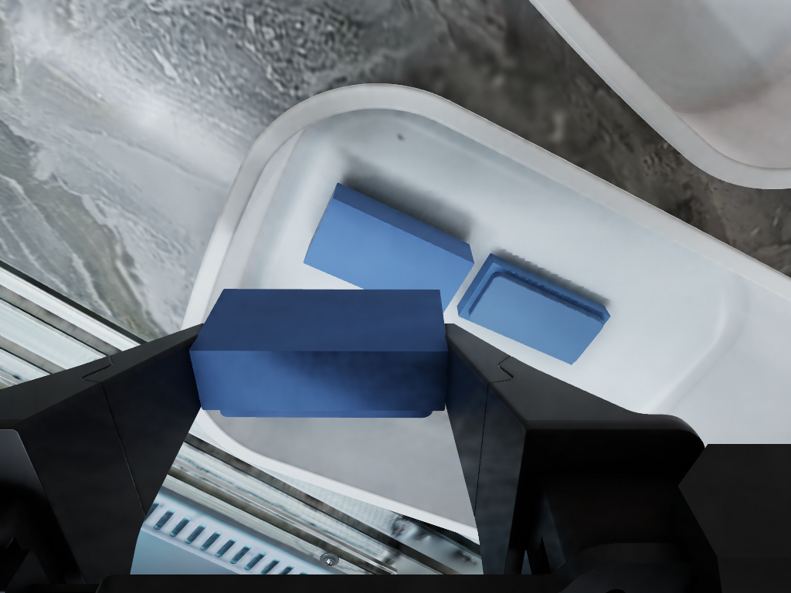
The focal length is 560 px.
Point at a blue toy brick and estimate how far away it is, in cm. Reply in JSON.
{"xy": [253, 335], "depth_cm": 14.3}
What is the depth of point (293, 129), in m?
0.17
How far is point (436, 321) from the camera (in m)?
0.15
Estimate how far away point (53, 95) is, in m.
0.23
